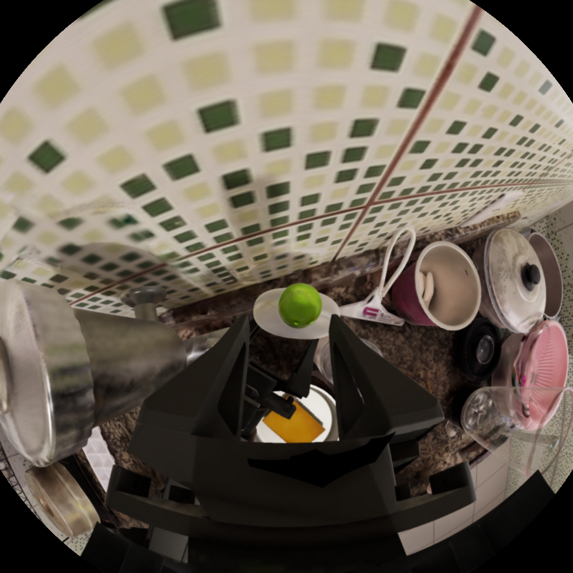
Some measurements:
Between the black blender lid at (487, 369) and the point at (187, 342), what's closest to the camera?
point at (187, 342)
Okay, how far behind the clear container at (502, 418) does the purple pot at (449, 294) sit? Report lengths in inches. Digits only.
5.5
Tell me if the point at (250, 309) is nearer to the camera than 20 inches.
Yes
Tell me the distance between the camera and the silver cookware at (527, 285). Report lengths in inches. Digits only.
10.6
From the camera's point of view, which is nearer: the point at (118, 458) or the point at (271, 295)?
point at (271, 295)
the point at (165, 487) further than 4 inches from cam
Yes
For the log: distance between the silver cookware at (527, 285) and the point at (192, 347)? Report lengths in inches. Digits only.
21.0
